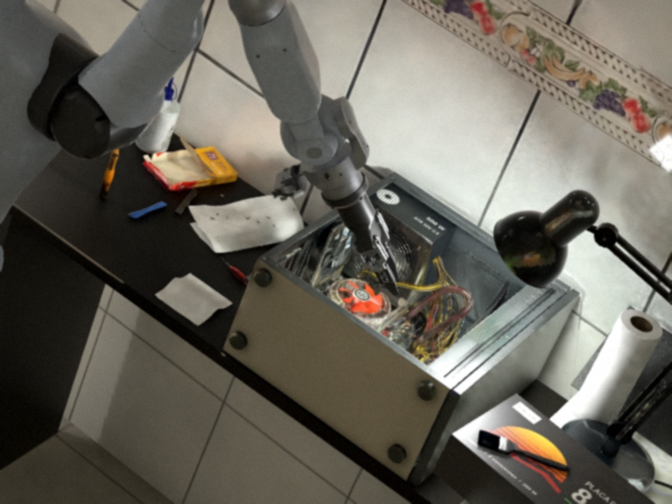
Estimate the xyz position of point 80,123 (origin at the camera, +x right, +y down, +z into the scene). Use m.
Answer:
(-0.344, -0.172, 2.495)

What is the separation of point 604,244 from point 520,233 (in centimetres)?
12.1

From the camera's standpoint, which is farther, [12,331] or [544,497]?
[12,331]

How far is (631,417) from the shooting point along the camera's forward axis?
2.805 meters

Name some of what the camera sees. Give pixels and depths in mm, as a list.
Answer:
- cotton swab box (200, 164): 3203 mm
- white paper towel roll (630, 338): 2783 mm
- black brush (489, 439): 2638 mm
- white paper towel sheet (197, 295): 2966 mm
- black desk lamp (536, 261): 2664 mm

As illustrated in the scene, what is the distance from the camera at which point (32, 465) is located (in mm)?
3675

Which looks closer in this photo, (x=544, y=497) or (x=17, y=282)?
(x=544, y=497)

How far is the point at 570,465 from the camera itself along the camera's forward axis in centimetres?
266.1

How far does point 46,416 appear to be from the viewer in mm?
3677

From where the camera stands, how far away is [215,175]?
10.642 ft

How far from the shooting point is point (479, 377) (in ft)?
8.973

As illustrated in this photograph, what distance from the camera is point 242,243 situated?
3.127 m

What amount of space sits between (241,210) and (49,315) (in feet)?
1.565

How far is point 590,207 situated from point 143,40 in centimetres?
68.4

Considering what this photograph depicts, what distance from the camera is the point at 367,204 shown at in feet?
8.759

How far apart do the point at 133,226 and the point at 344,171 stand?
1.927ft

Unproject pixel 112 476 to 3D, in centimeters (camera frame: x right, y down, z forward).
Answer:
(-44.8, 45.0, 372.1)

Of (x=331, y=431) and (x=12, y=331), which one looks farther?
(x=12, y=331)
